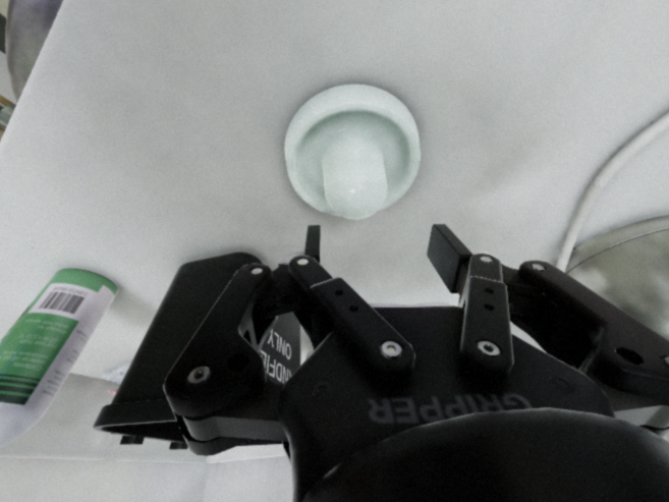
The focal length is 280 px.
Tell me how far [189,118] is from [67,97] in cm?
7.7

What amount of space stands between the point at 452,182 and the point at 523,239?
0.133 m

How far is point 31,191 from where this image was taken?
0.244 m

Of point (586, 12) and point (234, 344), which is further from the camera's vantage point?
point (586, 12)

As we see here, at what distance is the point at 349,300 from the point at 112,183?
25.9cm

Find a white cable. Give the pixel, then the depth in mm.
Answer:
[595,189], 249 mm

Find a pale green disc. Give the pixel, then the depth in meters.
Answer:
(327, 138), 0.203 meters

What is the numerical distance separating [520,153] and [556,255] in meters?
0.178

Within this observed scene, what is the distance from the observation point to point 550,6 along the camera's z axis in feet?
0.516

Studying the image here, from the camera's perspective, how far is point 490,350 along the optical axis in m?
0.073

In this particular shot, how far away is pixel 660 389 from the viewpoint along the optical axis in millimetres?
73

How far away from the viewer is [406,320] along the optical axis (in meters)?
0.092

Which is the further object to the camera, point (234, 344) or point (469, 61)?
point (469, 61)

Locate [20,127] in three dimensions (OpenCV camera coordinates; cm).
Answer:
(-22.7, -9.0, 20.0)

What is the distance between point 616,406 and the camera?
0.242ft

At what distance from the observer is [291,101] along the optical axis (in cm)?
19.2

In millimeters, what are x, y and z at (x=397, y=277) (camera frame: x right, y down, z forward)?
(82, 34, 365)

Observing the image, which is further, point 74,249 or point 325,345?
point 74,249

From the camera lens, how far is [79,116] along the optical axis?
0.641 ft
